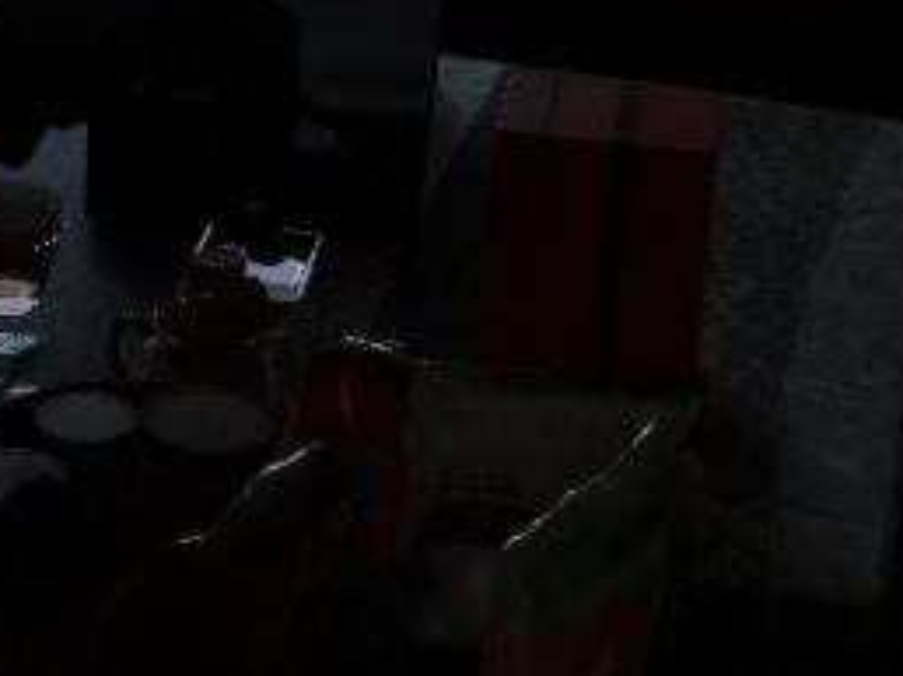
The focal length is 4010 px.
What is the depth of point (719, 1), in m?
4.074
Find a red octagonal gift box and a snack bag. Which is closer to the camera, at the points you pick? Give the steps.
Red octagonal gift box: pixel (537, 264), depth ≈ 293.0 cm
Snack bag: pixel (544, 674), depth ≈ 248.1 cm
Compare the depths: 248.1 < 293.0
Closer: snack bag
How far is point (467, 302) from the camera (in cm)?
327.0
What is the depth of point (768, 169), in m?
3.534
